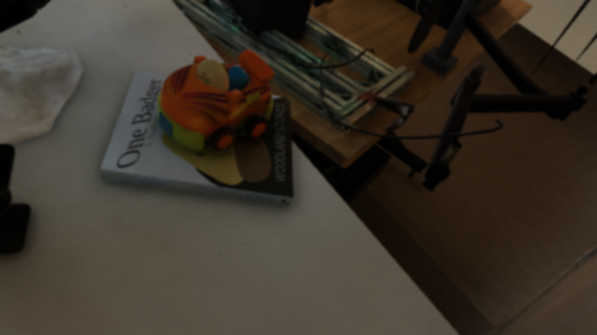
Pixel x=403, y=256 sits 186.1 centimeters from the camera.
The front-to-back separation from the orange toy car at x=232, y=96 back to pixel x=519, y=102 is 33.7 centimeters.
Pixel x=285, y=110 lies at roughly 54.4 centimeters from the camera.
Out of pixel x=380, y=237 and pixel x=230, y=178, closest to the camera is pixel x=230, y=178.
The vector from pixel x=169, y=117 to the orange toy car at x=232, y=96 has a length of 6.7 centimeters.
